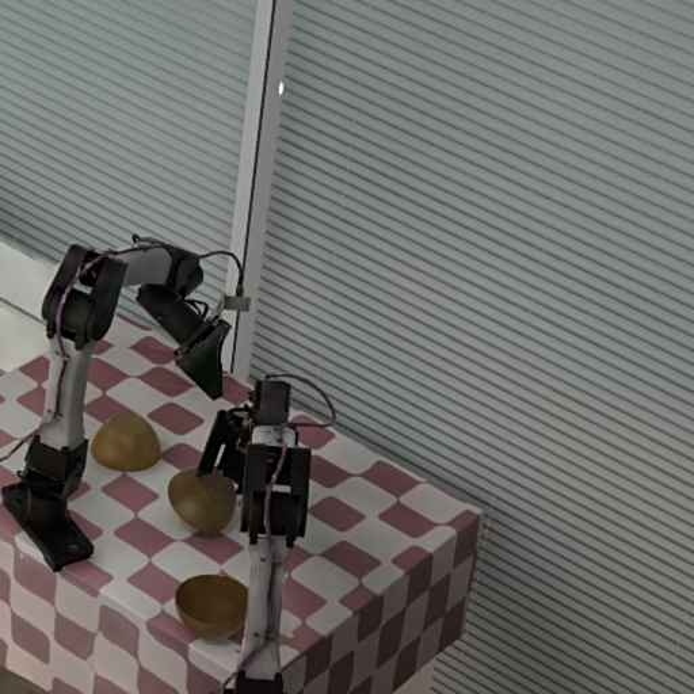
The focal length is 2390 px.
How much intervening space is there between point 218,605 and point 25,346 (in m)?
0.918

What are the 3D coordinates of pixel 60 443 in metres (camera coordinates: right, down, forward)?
(-0.442, 0.149, 3.685)

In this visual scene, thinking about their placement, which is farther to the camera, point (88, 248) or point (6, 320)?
point (6, 320)

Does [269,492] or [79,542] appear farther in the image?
[79,542]

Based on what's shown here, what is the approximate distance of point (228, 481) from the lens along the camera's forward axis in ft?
12.518

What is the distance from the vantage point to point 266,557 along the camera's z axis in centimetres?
330.9

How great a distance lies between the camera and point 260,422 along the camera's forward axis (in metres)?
3.557

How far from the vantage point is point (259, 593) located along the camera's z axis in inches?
130.18

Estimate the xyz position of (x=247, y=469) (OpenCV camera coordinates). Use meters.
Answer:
(-0.138, 0.170, 3.322)

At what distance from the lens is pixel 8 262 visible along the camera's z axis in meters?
4.340

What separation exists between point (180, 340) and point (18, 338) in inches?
25.71

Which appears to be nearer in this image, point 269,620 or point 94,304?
point 269,620

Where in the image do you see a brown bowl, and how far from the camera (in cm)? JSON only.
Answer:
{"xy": [212, 620], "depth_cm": 365.3}

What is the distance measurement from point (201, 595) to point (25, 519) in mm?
319

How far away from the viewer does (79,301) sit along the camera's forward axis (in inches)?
141.02

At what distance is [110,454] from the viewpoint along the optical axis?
12.908 feet

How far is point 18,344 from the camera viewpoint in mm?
4408

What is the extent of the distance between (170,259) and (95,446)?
382 millimetres
